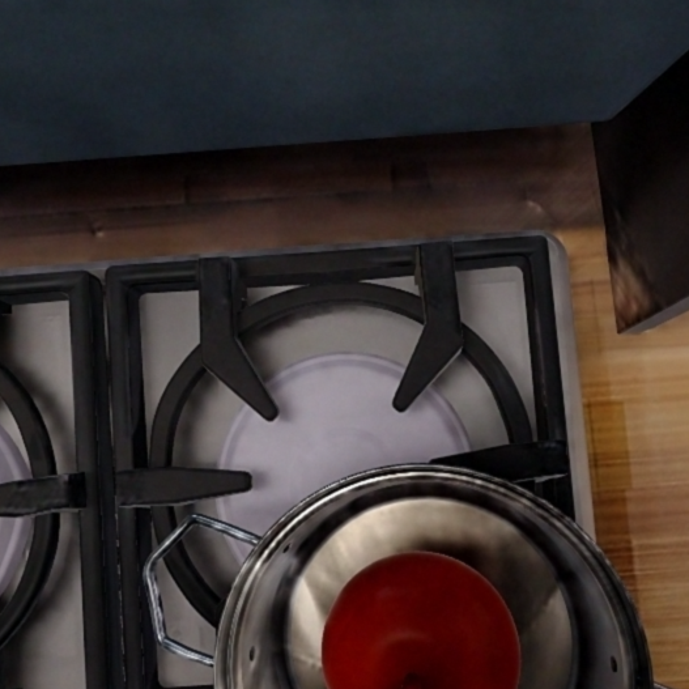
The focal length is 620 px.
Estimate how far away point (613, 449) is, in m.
0.204
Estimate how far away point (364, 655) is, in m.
0.132
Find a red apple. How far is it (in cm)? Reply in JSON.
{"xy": [428, 619], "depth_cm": 13.1}
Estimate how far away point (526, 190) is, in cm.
21.0
